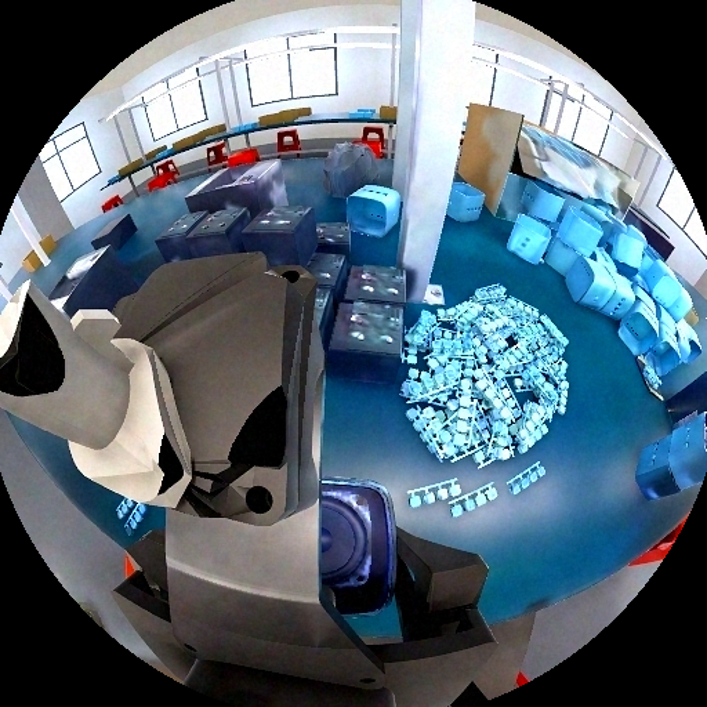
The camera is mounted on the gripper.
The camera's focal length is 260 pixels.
Operator: What's the range from the camera to the blue shell seen at (x=367, y=220)?
Options: 96 mm | 208 mm | 454 mm
Robot: 454 mm
Operator: From where this photo was taken, how far away is the white pillar seen at (x=446, y=97)?
Options: 549 mm | 258 mm | 121 mm
Robot: 121 mm
Operator: How far off is the button strip seen at (x=457, y=512) from whoever took this picture?
Options: 190 mm | 94 mm
Robot: 190 mm
